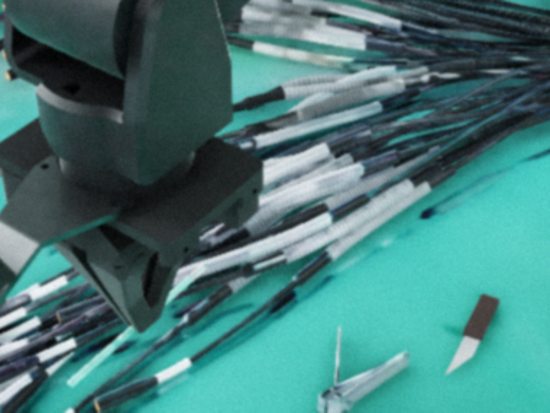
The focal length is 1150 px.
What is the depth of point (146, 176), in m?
0.439
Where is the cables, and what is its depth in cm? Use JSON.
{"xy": [350, 84], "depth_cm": 76.7}
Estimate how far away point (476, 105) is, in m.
0.742
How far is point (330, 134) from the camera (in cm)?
74.2
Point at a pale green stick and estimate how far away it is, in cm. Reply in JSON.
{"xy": [125, 334], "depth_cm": 53.8}
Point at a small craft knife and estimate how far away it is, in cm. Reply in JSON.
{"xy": [471, 338], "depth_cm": 61.3}
